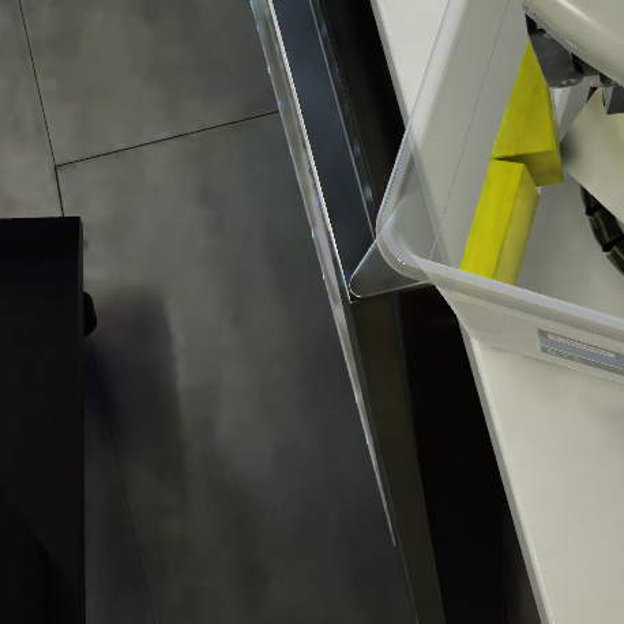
From where the camera stands, is point 438,609 or the black segmented tube located at 623,263 closer? The black segmented tube located at 623,263
From where the camera stands, is the yellow rectangular block located at 502,228 or point 538,4 closer? Point 538,4
From where the camera stands, is point 493,380 or point 56,617 closer? Point 493,380
From where the camera stands, is point 303,183 or point 474,432 closer? Point 474,432
please estimate depth for point 285,3 103.8 cm
How far is the black segmented tube located at 623,263 away from the yellow rectangular block located at 502,228? 5.0 cm
